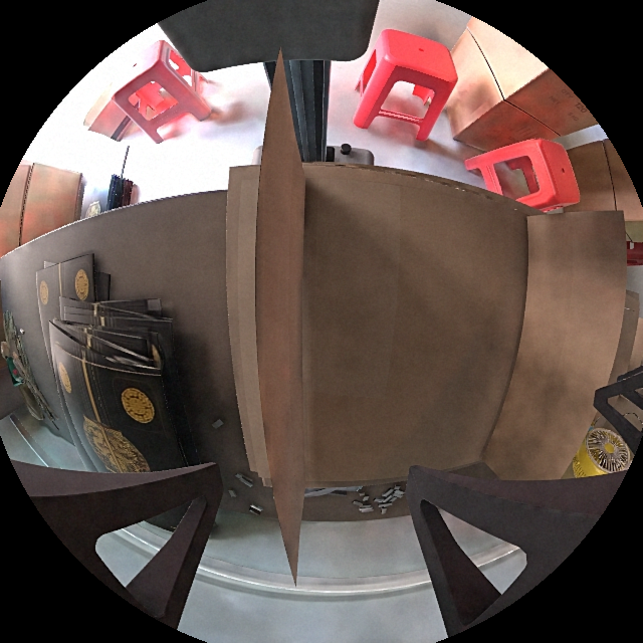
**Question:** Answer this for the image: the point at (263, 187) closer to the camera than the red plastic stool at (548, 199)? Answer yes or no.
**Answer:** yes

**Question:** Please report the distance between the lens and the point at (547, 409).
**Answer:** 180 millimeters

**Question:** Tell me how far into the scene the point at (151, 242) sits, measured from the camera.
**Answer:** 252 millimeters

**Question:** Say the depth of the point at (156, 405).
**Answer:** 230 millimeters

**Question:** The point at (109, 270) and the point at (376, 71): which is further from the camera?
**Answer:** the point at (376, 71)

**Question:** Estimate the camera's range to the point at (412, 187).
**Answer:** 202 millimeters

